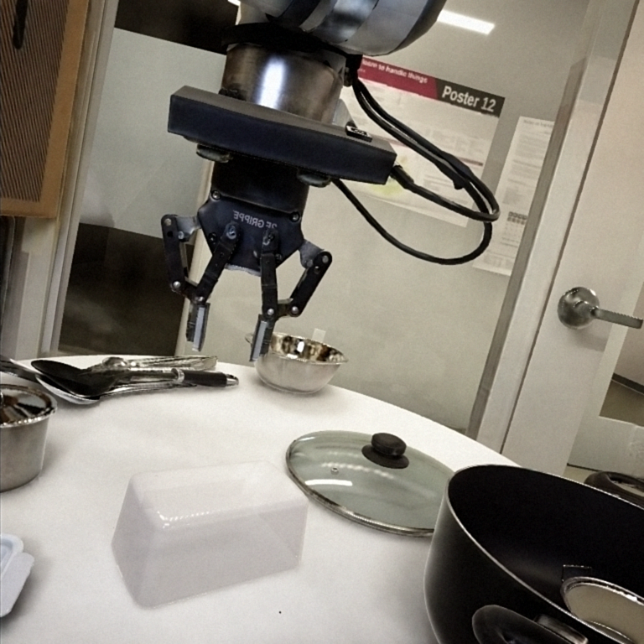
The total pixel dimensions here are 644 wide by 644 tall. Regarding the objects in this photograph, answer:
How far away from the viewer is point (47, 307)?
41.42 inches

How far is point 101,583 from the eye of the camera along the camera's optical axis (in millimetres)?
359

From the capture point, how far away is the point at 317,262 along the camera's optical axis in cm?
38.8

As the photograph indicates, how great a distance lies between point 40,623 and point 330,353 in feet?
2.328

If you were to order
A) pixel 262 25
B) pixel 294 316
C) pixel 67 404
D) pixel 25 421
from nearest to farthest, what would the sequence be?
pixel 262 25
pixel 294 316
pixel 25 421
pixel 67 404

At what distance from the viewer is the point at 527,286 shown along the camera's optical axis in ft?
3.638

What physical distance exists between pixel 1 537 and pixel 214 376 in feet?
1.536

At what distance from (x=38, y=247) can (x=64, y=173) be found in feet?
0.538

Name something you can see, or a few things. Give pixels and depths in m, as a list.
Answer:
- black kitchen utensil [90, 388]: 0.647 m
- translucent cover [204, 516]: 0.361 m
- steel mixing bowl [294, 355]: 1.010 m

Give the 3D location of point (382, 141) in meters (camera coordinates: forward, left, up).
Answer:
(0.313, -0.039, 0.115)

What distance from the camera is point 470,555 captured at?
328mm

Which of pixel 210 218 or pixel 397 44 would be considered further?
pixel 210 218

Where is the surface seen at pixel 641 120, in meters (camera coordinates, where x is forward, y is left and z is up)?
(1.053, -0.687, 0.433)

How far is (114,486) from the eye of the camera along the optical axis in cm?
48.2

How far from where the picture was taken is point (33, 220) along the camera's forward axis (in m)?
1.023

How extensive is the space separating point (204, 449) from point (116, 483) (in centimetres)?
13.0

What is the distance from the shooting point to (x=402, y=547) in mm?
492

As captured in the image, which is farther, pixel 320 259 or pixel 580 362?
pixel 580 362
